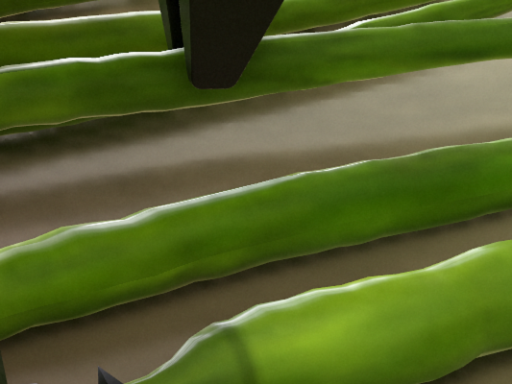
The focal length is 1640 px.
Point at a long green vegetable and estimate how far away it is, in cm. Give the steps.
Location: (106, 94)
Endpoints: (362, 27), (369, 79)
Size in the image = √((369 − 362)² + (79 − 27)²) = 52 px
Physical size ≈ 1.3 cm
Distance from the camera = focal length × physical size / size in the image = 1640 × 1.3 / 52 = 41.0 cm
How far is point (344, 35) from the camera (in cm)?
40.7
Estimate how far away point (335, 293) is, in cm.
27.9
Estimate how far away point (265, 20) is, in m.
0.39
